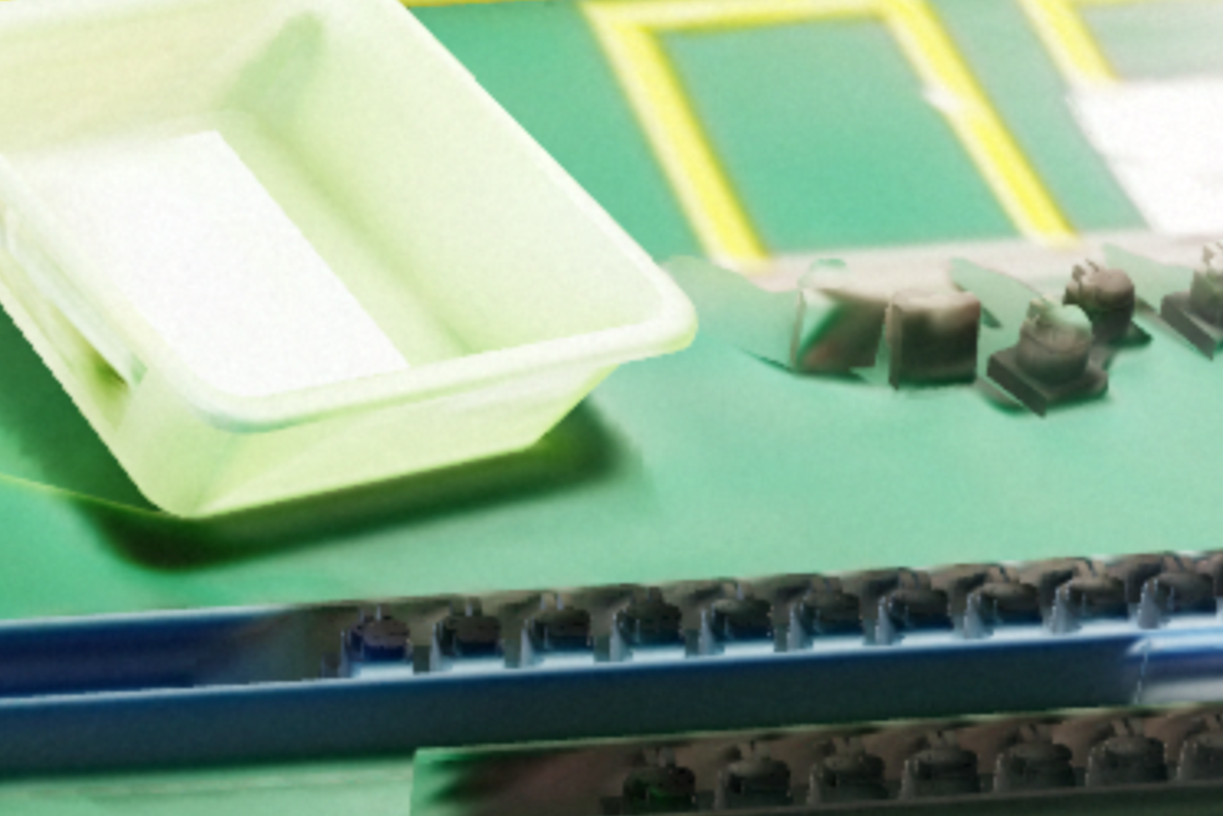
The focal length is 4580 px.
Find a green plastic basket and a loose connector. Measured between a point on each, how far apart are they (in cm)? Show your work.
Green plastic basket: at (552, 290), depth ≈ 228.4 cm
Loose connector: at (949, 342), depth ≈ 231.5 cm
Offset in the image plane ≈ 20.5 cm
Depth offset = 231.5 - 228.4 = 3.1 cm
Total distance = sqrt(offset in the image plane^2 + depth offset^2) = sqrt(20.5^2 + 3.1^2) = 20.7 cm
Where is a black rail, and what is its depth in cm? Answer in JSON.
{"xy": [785, 791], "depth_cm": 197.9}
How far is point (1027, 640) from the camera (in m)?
2.089
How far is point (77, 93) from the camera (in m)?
2.448
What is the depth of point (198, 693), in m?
2.038
